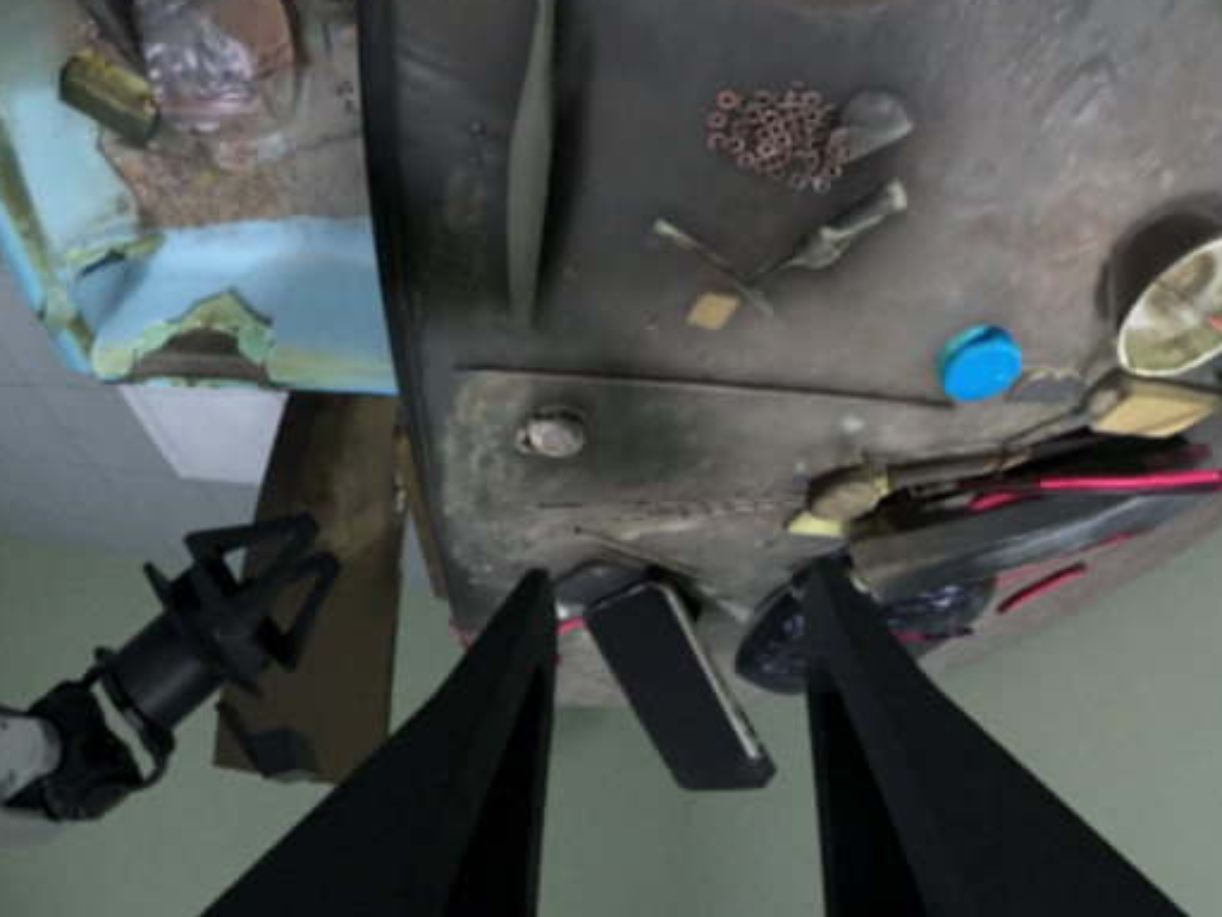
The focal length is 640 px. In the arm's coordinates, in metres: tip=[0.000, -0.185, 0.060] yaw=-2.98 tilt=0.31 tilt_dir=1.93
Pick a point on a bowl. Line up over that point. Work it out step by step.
Bowl: pixel (1196, 237)
Going straight down, the gripper lands at: (653, 198)
Gap right in the image ≈ 0.159 m
Gap up in the image ≈ 0.017 m, after correcting for the viewing angle (in raw pixels, the point is below the landing spot)
Image right, in the arm's axes = (cos(yaw), sin(yaw)) = (cos(-2.98), sin(-2.98)) = (-0.987, -0.161)
Image up, in the arm's axes = (-sin(yaw), cos(yaw)) = (0.161, -0.987)
Move = gap right * image right + gap up * image up = 0.159 * (-0.987, -0.161) + 0.017 * (0.161, -0.987) = (-0.154, -0.042) m
New position = tip + move = (0.000, -0.185) + (-0.154, -0.042) = (-0.154, -0.227) m
Length of the move = sqrt((-0.154)^2 + (-0.042)^2) = 0.160 m
Lined up before moving (within 0.02 m)? 0.160 >= 0.02, so no
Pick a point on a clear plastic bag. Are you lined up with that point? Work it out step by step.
Clear plastic bag: pixel (239, 65)
Going straight down, the gripper lands at: (653, 198)
Gap right in the image ≈ -0.150 m
Gap up in the image ≈ 0.033 m
Image right, in the arm's axes = (cos(yaw), sin(yaw)) = (cos(-2.98), sin(-2.98)) = (-0.987, -0.161)
Image up, in the arm's axes = (-sin(yaw), cos(yaw)) = (0.161, -0.987)
Move = gap right * image right + gap up * image up = -0.150 * (-0.987, -0.161) + 0.033 * (0.161, -0.987) = (0.153, -0.008) m
New position = tip + move = (0.000, -0.185) + (0.153, -0.008) = (0.153, -0.193) m
Length of the move = sqrt(0.153^2 + (-0.008)^2) = 0.153 m
Lined up (within 0.02 m)? 0.153 >= 0.02, so no
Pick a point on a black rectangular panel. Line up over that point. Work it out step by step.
Black rectangular panel: pixel (643, 655)
Going straight down, the gripper lands at: (653, 198)
Gap right in the image ≈ -0.017 m
Gap up in the image ≈ -0.278 m
Image right, in the arm's axes = (cos(yaw), sin(yaw)) = (cos(-2.98), sin(-2.98)) = (-0.987, -0.161)
Image up, in the arm's axes = (-sin(yaw), cos(yaw)) = (0.161, -0.987)
Move = gap right * image right + gap up * image up = -0.017 * (-0.987, -0.161) + (-0.278) * (0.161, -0.987) = (-0.028, 0.277) m
New position = tip + move = (0.000, -0.185) + (-0.028, 0.277) = (-0.028, 0.092) m
Length of the move = sqrt((-0.028)^2 + 0.277^2) = 0.278 m
Lined up before moving (within 0.02 m)? 0.278 >= 0.02, so no
